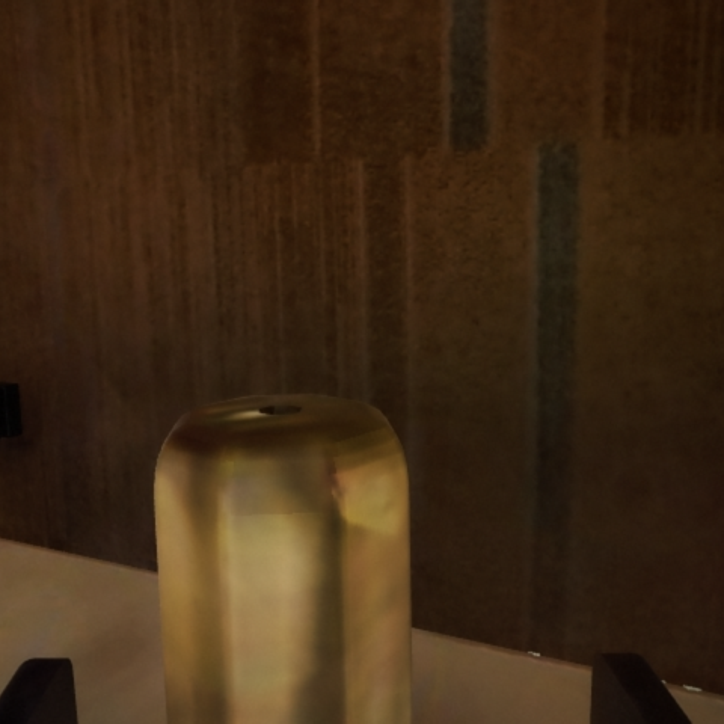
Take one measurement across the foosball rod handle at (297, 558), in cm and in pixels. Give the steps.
Actual size ~ 3.3 cm
Edge pixels: (157, 561), (410, 557)
Size in pixels = sqrt((410 - 157)**2 + (561 - 557)**2) = 253 px
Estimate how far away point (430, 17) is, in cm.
89.3
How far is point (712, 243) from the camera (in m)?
0.794
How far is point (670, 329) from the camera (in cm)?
82.4
